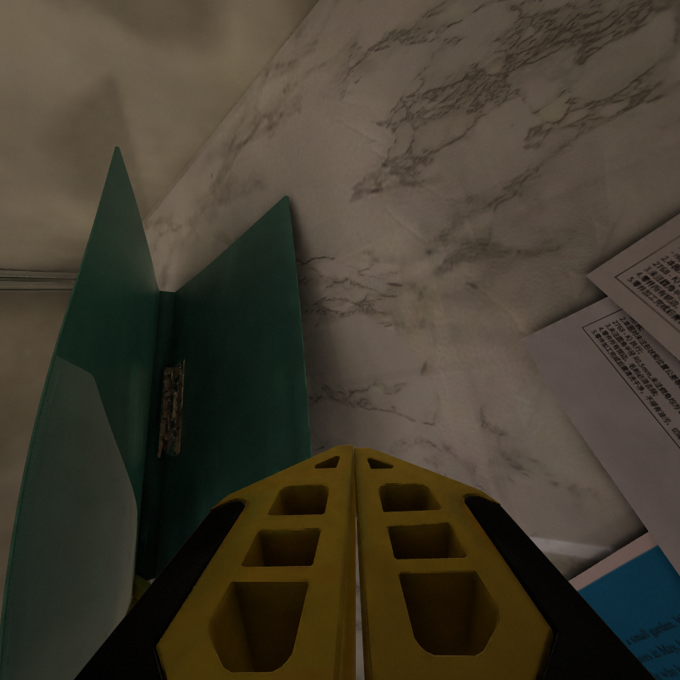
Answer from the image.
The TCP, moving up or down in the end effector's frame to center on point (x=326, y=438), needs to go 11.9 cm down.
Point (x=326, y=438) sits 18.3 cm from the gripper's fingertips.
